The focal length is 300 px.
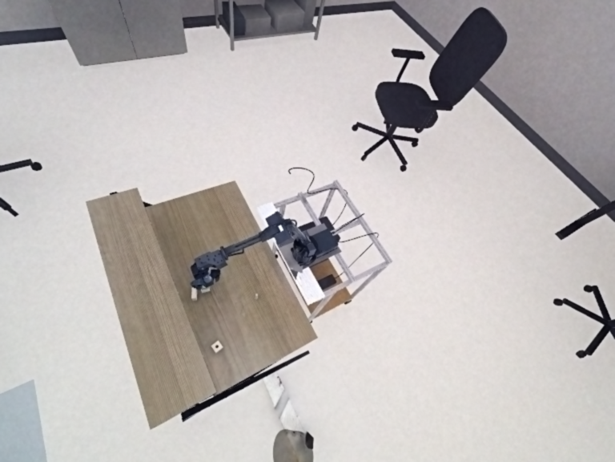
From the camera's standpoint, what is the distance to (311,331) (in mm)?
1150

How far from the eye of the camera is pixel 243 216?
1.337m

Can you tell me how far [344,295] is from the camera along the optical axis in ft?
6.003

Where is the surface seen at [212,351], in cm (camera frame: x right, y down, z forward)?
(-33.3, 42.3, 105.5)

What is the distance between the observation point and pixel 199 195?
135.0cm

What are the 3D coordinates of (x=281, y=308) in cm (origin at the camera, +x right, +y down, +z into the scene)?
(-10.2, 30.1, 117.3)

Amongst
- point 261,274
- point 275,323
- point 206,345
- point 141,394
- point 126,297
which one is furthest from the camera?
point 261,274

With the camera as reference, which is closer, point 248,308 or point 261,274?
point 248,308

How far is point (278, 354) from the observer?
1091 millimetres

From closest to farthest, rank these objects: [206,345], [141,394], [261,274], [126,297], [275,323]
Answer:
[141,394], [126,297], [206,345], [275,323], [261,274]

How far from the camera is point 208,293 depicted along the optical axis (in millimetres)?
1150

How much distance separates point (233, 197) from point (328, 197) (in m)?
0.541

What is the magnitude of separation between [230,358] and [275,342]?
0.541 feet

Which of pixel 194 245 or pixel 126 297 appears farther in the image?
pixel 194 245

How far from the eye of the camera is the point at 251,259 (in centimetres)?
124.8

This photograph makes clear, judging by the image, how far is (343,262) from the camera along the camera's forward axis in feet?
4.347

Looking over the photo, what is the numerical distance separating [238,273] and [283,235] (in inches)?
14.70

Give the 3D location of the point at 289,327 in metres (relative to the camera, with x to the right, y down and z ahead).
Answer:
(-0.068, 0.367, 1.143)

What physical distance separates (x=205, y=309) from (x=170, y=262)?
0.236 meters

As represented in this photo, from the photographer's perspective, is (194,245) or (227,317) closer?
(227,317)

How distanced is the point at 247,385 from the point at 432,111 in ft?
6.732

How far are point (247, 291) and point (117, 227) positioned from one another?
520mm

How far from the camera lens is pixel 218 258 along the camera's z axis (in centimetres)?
90.3
